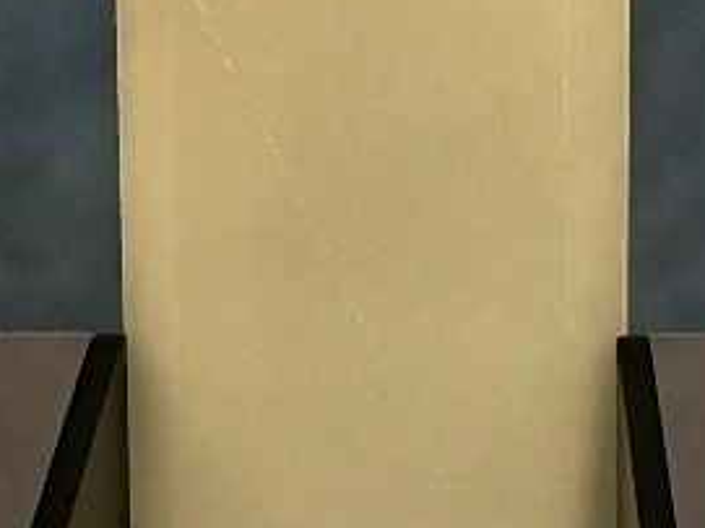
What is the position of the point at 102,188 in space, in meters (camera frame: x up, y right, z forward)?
(0.006, -0.019, 0.152)

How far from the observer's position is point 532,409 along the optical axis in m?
0.094

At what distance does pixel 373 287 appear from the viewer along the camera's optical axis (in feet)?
0.308

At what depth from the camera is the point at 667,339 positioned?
94 mm

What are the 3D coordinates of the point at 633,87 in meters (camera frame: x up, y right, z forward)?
(0.014, 0.022, 0.147)

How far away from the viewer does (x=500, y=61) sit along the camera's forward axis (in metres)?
0.091

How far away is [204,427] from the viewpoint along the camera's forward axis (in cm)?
9.6

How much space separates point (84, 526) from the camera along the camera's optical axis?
0.088 metres

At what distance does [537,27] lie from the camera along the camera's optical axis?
91 mm

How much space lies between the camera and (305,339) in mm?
95

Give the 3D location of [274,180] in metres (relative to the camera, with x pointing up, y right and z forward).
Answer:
(0.004, -0.004, 0.093)

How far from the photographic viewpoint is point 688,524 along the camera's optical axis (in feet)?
0.272
